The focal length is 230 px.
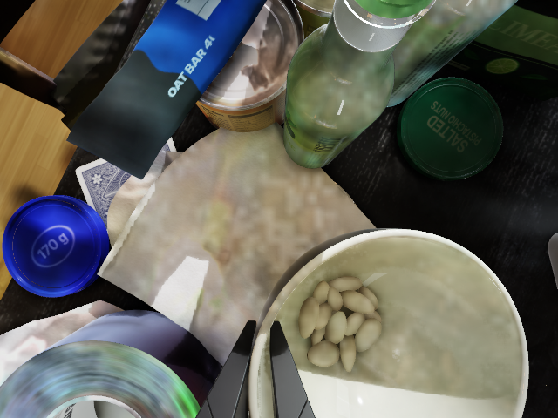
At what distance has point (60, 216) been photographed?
189 mm

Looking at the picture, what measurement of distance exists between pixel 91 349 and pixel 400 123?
0.923 ft

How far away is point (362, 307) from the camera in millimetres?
142

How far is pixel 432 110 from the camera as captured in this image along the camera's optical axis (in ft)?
0.633

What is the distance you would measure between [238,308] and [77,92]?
1.956ft

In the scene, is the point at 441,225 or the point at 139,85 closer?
the point at 139,85

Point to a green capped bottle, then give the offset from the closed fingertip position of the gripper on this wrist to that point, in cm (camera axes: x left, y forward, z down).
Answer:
[356, 83], offset (-3.6, -2.6, -10.1)

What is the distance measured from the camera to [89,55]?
487mm

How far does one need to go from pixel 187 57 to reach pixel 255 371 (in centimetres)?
15.5

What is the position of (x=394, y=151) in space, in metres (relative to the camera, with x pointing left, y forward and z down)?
(-0.101, 0.199, -0.051)

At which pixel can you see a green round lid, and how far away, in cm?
(442,143), 19.3 cm

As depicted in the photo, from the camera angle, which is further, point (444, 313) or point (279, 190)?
point (279, 190)

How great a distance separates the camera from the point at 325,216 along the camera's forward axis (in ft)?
0.627

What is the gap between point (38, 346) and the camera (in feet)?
0.623

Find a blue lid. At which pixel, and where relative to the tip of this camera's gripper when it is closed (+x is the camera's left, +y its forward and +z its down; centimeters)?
(76, 246), offset (16.0, 8.1, -2.5)

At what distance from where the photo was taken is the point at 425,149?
0.193 metres

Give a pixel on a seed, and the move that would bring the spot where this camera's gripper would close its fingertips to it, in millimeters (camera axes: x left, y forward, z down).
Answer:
[323, 354], offset (-34, 26, 30)

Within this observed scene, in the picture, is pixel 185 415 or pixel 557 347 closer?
pixel 185 415

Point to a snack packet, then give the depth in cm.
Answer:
[114, 117], 12.8 cm

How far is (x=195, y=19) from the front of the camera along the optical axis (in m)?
0.127

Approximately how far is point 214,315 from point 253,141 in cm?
14.8

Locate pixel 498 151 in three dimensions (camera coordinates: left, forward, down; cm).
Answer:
(-19.2, 20.0, -5.0)
